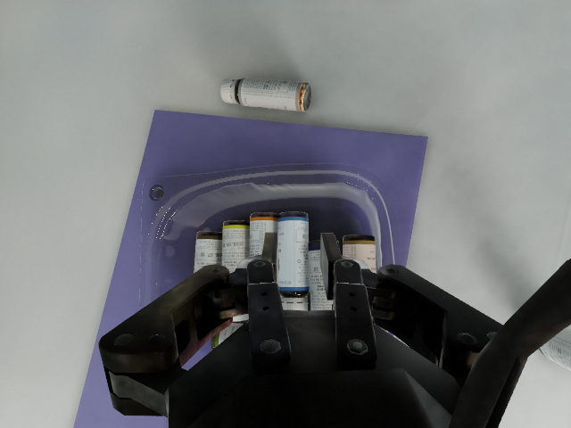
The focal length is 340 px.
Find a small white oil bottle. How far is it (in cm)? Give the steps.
Pixel: (252, 96)
Edge pixels: (234, 91), (311, 97)
Span in pixels = √((311 - 234)² + (97 - 91)²) = 77 px
Physical span ≈ 6.6 cm
Depth = focal length × physical span / span in pixels = 340 × 6.6 / 77 = 29.1 cm
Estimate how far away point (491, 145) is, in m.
0.26
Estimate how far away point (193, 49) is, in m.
0.34
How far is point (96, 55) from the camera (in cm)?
37.8
